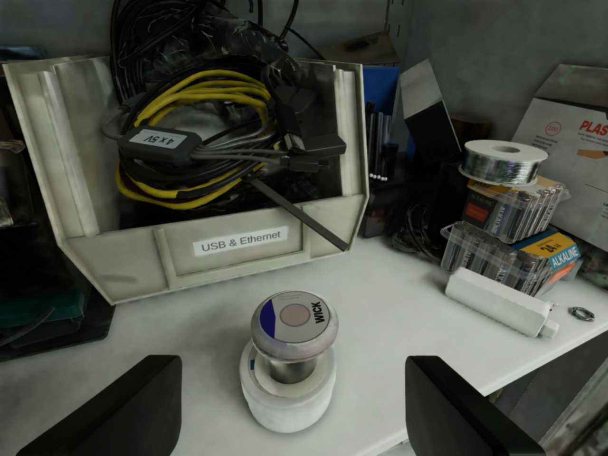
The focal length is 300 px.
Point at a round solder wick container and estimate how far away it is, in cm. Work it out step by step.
Location: (292, 312)
Edges: (250, 326), (338, 326)
Size in the image = 338 - 250 = 88 px
Actual size ≈ 4.3 cm
Distance from the camera = focal length * actual size / size in the image = 300 * 4.3 / 88 = 14.7 cm
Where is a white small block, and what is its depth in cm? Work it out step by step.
Location: (479, 289)
Edges: (496, 320), (510, 287)
Size in the image = sqrt((510 - 496)^2 + (320 - 287)^2) = 36 px
Actual size ≈ 2.9 cm
Distance from the camera = focal length * actual size / size in the image = 300 * 2.9 / 36 = 24.2 cm
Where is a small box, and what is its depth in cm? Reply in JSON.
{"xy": [430, 102], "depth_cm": 29.8}
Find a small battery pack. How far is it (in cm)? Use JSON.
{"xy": [511, 221], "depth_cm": 23.9}
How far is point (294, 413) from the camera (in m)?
0.159
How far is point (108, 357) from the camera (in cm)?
21.3
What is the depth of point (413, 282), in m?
0.286
